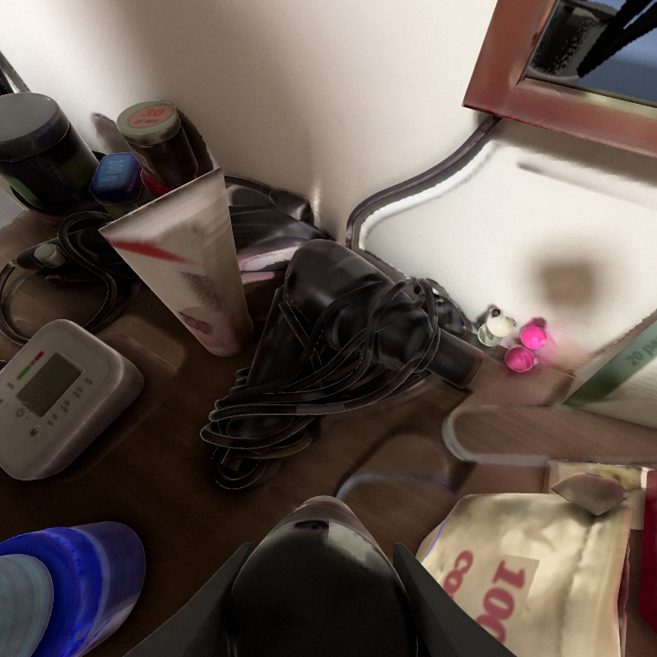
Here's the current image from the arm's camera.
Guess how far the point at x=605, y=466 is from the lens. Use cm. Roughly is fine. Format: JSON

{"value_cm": 24}

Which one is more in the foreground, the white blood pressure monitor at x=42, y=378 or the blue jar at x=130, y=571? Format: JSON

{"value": "blue jar"}

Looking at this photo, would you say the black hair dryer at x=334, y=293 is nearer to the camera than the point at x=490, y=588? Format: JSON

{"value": false}

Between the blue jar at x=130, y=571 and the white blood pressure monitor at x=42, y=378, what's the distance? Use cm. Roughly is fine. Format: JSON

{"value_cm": 16}

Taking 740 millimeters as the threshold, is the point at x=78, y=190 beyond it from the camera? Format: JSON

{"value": false}

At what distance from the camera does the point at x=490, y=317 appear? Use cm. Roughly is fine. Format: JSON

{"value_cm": 28}

